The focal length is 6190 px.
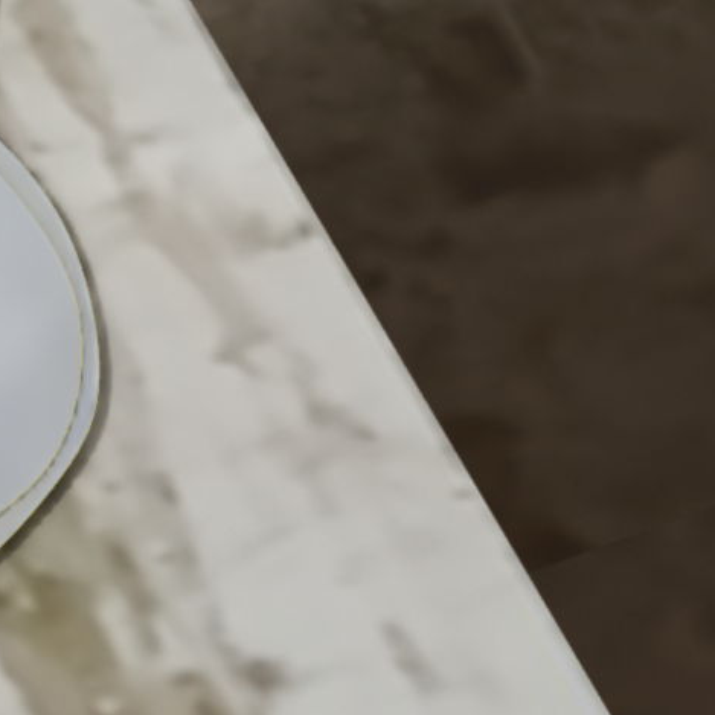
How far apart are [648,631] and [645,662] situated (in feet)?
0.04

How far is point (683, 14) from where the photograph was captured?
2.19 metres

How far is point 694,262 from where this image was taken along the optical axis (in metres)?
2.14

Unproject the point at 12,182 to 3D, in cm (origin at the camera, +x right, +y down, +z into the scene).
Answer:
(-5.6, -2.8, 99.6)

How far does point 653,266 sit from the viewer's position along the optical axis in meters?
2.13

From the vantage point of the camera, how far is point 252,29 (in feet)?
7.11

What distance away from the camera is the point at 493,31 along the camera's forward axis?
2178 mm

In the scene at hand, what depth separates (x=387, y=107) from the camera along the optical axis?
2.16m

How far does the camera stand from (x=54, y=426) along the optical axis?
3.189ft

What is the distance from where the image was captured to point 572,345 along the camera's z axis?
83.24 inches

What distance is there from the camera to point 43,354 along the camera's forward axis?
97.9 centimetres

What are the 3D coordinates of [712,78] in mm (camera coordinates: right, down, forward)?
(125, -98, 2179)

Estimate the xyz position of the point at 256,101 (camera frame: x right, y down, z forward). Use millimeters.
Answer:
(-35, -89, 2151)
